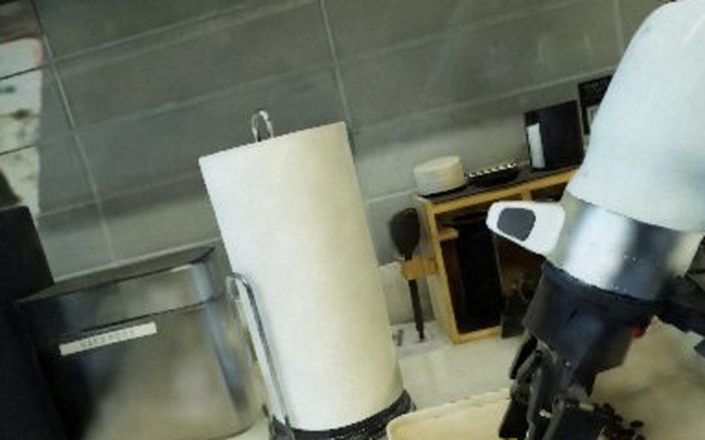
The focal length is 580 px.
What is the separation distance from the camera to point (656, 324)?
0.567 m

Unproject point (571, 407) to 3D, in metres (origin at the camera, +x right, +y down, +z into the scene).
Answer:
(0.137, 0.121, 0.367)

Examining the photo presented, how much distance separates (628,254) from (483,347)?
1.389 ft

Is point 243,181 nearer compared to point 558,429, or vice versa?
point 558,429

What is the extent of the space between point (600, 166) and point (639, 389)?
0.281 metres

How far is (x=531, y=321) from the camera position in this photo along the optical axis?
0.424 m

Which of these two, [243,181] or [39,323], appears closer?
[243,181]

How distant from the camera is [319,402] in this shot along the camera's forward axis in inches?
21.30

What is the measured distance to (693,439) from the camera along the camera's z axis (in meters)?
0.460

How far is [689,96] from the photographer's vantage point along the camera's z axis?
345mm

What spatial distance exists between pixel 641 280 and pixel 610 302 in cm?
2.2

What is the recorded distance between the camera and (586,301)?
38.7 cm

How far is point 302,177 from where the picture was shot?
1.707 feet

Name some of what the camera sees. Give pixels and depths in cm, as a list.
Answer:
- paper towel holder (295, 437): 56.4 cm
- black canister (554, 133): 79.4 cm
- paper towel roll (323, 232): 52.8 cm

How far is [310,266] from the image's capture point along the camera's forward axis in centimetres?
52.6

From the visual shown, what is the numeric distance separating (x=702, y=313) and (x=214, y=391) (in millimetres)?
479

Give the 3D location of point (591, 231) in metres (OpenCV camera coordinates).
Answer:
(0.147, 0.010, 0.377)

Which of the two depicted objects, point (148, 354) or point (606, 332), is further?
point (148, 354)
